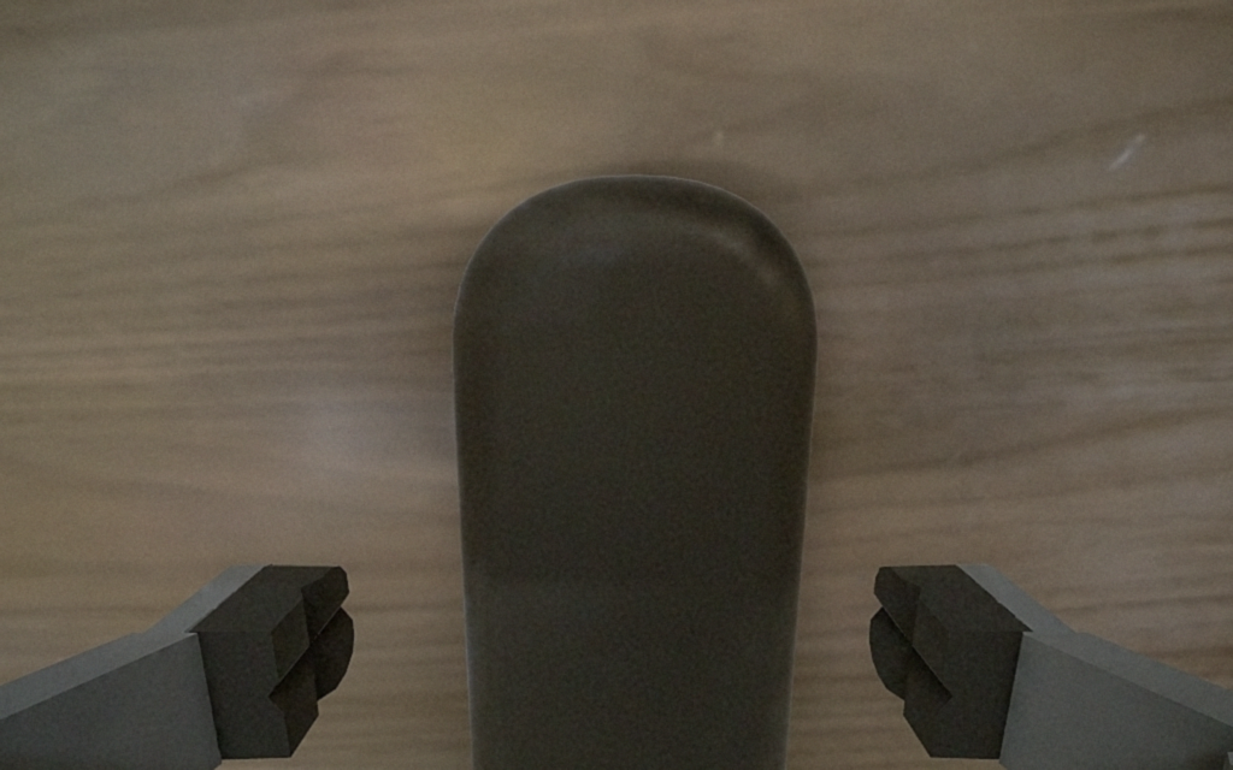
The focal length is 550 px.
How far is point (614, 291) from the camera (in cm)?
8.4
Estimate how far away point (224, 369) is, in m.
0.123
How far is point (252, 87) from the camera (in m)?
0.111
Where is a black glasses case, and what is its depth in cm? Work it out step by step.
Position in the image: (624, 568)
Edge pixels: (457, 472), (808, 472)
Span in the image = 808 - 457 = 351 px
Physical span ~ 5.9 cm
Depth = focal length * physical span / span in the image = 550 * 5.9 / 351 = 9.2 cm
